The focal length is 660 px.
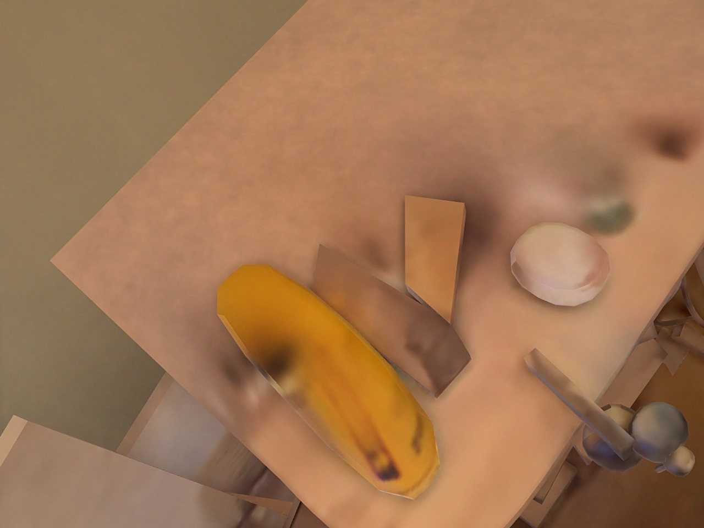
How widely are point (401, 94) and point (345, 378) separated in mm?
381

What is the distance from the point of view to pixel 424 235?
2.149 ft

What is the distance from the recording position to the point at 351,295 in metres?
0.64

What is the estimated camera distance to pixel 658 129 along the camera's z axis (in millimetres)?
663

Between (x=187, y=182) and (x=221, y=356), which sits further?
(x=187, y=182)

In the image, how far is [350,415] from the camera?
0.55 metres

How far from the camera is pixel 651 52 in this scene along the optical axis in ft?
2.35

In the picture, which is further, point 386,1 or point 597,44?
point 386,1

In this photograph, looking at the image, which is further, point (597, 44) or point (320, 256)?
point (597, 44)

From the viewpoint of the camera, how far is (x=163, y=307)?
0.72 m

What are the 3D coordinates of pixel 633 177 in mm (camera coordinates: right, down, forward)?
(276, -84, 642)

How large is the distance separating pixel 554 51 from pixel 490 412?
0.43 meters

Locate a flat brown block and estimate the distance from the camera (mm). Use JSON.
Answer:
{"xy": [418, 342], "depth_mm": 593}

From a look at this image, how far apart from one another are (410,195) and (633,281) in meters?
0.24

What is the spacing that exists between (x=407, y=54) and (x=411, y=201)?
0.24 metres

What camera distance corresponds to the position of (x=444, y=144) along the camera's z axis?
0.73 meters

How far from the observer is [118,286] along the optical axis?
75.6 centimetres

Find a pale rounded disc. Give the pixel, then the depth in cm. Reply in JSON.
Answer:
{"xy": [564, 251], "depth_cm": 56.6}

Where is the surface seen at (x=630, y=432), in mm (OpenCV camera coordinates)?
(208, 126, 490)
